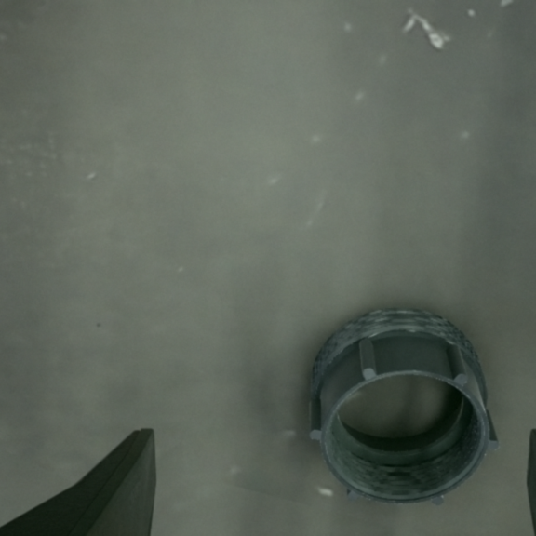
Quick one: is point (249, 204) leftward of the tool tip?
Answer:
Yep.
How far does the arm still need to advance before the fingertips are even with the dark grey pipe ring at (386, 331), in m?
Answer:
0.082 metres.
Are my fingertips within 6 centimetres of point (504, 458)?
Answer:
Nope.
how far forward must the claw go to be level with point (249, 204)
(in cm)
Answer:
8.2 centimetres.
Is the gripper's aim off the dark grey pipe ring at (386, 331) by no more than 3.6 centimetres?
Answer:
Yep.
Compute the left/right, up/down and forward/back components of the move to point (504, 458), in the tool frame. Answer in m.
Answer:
0.062 metres right, then 0.035 metres down, then 0.115 metres forward.
